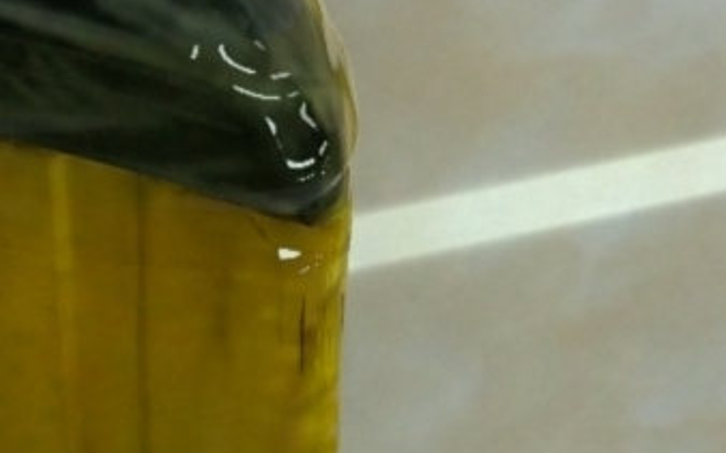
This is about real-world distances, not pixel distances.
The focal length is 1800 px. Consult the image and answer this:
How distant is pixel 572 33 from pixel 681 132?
1.9cm

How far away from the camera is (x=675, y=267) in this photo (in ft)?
0.675

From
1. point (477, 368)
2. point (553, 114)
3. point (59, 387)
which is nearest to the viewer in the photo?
point (59, 387)

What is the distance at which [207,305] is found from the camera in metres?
0.094

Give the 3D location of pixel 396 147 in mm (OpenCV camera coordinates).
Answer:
(3, -8, 187)

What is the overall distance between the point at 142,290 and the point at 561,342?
0.404 ft

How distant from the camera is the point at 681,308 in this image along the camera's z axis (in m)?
0.210

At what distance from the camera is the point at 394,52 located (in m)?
0.178

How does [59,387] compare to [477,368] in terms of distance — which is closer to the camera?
[59,387]

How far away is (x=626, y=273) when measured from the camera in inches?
8.07

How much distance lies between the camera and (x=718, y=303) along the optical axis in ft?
0.692

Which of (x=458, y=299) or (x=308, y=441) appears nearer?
(x=308, y=441)

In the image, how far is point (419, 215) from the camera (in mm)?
194

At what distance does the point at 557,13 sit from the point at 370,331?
0.046 metres

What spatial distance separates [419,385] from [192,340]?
118 mm

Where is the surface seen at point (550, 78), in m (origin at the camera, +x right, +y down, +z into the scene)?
(0.019, -0.015, 0.184)

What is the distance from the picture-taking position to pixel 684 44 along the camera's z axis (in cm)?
18.4

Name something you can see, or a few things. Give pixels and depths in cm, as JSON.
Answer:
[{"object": "yellow utility knife", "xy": [74, 299], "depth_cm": 9.4}]
